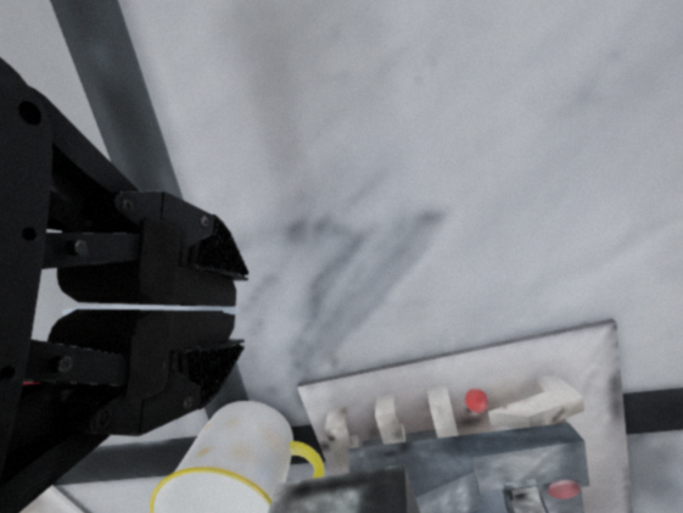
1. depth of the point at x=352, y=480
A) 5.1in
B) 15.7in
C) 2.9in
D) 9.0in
D
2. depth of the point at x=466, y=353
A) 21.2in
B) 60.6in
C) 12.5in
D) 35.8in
C
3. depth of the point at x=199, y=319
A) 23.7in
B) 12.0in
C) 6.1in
C
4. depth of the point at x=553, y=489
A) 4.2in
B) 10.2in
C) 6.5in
B
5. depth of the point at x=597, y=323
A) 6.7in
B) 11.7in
B
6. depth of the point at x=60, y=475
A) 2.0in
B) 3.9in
B
